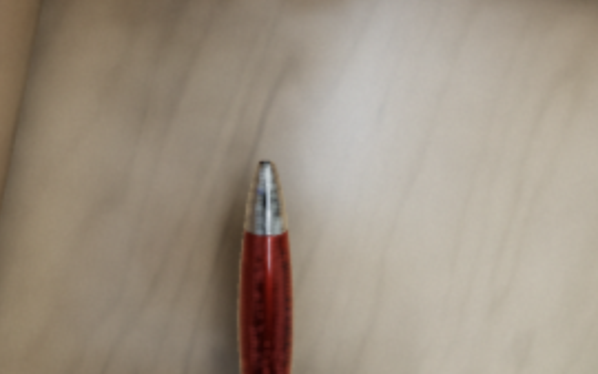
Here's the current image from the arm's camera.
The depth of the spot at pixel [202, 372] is 0.14 m.
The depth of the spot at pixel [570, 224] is 0.13 m.
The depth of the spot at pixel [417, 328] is 0.14 m.
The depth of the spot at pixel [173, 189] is 0.12 m.
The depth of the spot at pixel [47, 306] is 0.13 m.
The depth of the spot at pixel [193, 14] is 0.11 m.
